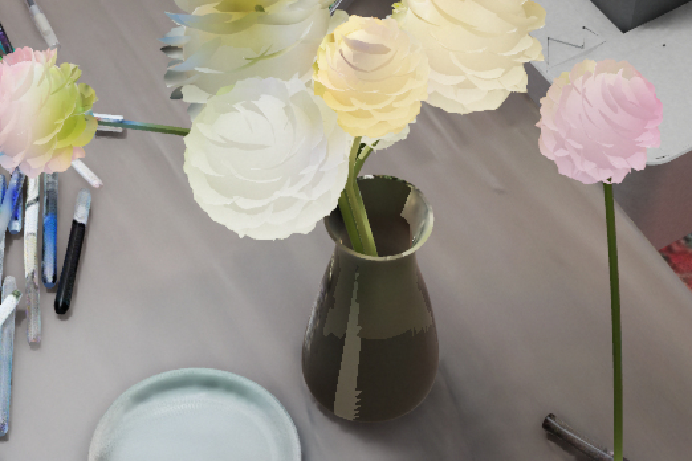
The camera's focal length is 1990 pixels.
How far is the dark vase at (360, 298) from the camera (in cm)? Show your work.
Actual size ~ 8.5 cm
Edges: (314, 298), (429, 298)
Size in pixels = 429 - 314 = 115 px
Depth = focal length * actual size / size in pixels = 1990 * 8.5 / 115 = 147.1 cm
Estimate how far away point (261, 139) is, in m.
1.24
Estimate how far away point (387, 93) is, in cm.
127.5
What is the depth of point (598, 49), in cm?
240.9
